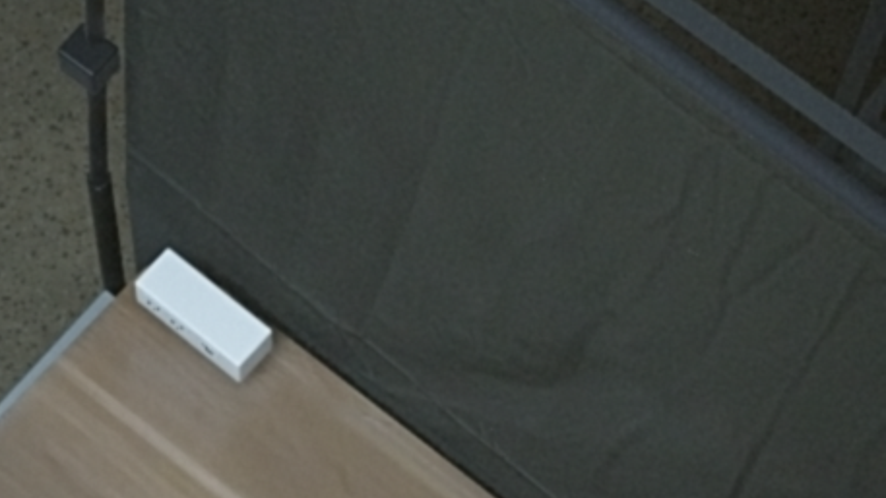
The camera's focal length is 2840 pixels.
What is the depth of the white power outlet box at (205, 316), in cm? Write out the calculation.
Actual size ≈ 14.1 cm
Edges: (147, 269), (260, 360)
Size in pixels = √((260 - 147)² + (360 - 269)²) = 145 px
Distance = focal length × actual size / size in pixels = 2840 × 14.1 / 145 = 276.2 cm
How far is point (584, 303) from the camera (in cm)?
236.3
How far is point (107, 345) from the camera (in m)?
2.800
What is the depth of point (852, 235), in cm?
200.7
